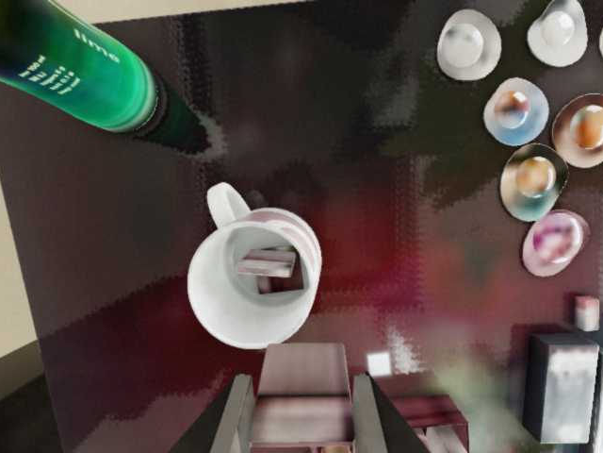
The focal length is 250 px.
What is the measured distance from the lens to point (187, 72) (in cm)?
23.9

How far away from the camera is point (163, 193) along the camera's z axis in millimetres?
251

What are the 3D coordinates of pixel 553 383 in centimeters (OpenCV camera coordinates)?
(24.7, 15.3, 22.9)

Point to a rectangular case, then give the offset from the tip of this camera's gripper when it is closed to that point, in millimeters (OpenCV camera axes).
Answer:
(551, 398), offset (245, 96, 124)

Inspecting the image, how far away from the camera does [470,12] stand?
0.722ft

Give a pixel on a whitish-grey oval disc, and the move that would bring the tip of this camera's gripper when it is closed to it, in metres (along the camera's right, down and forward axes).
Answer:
[474, 36], offset (0.158, -0.247, 0.113)

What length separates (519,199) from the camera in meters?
0.233

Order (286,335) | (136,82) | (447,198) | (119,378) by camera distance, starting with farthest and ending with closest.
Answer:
(119,378), (447,198), (136,82), (286,335)

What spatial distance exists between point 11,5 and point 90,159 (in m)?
0.142

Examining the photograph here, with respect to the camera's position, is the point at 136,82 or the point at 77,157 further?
the point at 77,157

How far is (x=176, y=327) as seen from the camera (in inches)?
10.38

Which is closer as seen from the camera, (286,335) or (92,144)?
(286,335)

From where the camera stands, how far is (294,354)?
0.134 metres

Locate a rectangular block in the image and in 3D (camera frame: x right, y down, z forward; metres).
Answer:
(314, 377), at (0.007, 0.074, 0.122)

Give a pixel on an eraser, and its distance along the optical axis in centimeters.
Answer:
(588, 318), 23.2 centimeters

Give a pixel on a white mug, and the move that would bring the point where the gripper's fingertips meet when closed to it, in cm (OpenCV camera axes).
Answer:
[217,278], offset (-7.3, -2.8, 11.1)

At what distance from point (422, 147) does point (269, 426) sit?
0.245m

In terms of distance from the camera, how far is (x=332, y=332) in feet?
0.843

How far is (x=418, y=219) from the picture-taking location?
24.2 centimetres

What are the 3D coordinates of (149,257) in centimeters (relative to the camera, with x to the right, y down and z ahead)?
(-15.1, 3.1, 25.8)

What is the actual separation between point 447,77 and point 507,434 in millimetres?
379

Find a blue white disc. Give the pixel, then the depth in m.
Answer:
[508, 115], 0.224 m

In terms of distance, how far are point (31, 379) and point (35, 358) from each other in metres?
0.092
